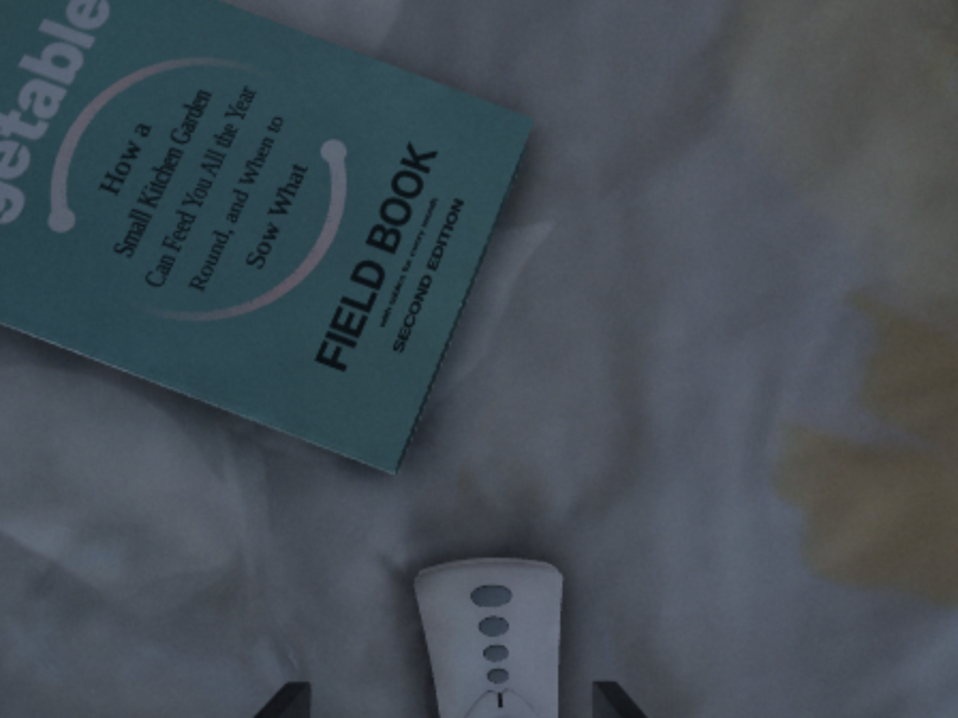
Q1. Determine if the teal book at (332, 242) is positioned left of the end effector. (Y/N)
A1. Y.

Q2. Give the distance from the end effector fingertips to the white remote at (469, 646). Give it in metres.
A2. 0.064 m.

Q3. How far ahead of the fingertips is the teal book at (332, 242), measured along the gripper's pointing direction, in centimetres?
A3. 6.3 cm.

